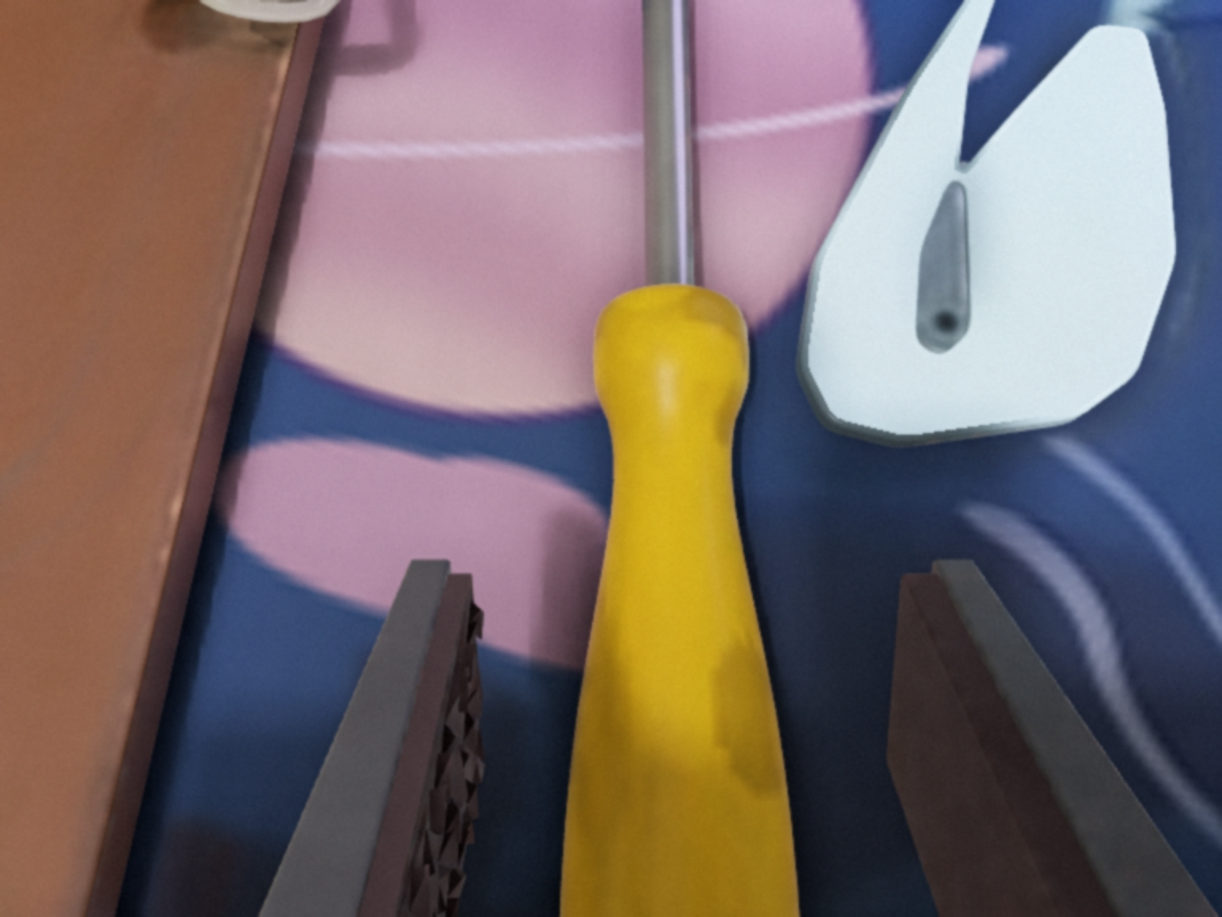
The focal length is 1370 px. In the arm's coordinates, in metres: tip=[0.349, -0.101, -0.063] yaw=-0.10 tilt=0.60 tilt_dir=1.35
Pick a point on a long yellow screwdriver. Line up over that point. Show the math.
Long yellow screwdriver: at (684, 721)
Going straight down, the gripper lands at: (653, 691)
Offset right in the picture ≈ 0.003 m
Offset up in the picture ≈ -0.004 m
Picture right, in the arm's axes = (cos(yaw), sin(yaw)) = (cos(-0.10), sin(-0.10)) = (0.995, -0.100)
Picture up, in the arm's axes = (-sin(yaw), cos(yaw)) = (0.100, 0.995)
Move = offset right × picture right + offset up × picture up = 0.003 × (0.995, -0.100) + (-0.004) × (0.100, 0.995) = (0.003, -0.004) m
Goal = tip + move = (0.349, -0.101) + (0.003, -0.004) = (0.352, -0.105) m
Distance to move = √(0.003² + (-0.004)²) = 0.005 m
Lined up before the move (within 0.02 m)? 0.005 < 0.02, so yes
